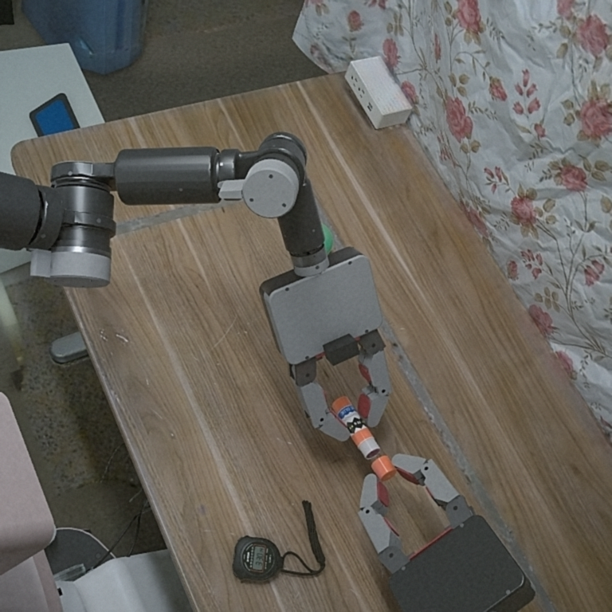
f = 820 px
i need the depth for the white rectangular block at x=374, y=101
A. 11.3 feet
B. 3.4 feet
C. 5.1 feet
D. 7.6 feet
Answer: C
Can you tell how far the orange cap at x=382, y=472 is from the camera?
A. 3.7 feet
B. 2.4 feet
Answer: A
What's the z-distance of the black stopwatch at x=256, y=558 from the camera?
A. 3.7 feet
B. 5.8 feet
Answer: A
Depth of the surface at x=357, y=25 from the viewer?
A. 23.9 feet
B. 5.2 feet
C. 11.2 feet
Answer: B
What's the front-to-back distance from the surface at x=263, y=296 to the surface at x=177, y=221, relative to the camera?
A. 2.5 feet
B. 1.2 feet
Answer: B
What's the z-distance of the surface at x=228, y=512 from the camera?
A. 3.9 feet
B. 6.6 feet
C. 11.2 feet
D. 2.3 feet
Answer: A
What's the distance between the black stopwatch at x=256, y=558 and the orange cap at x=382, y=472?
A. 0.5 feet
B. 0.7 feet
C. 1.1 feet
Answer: B
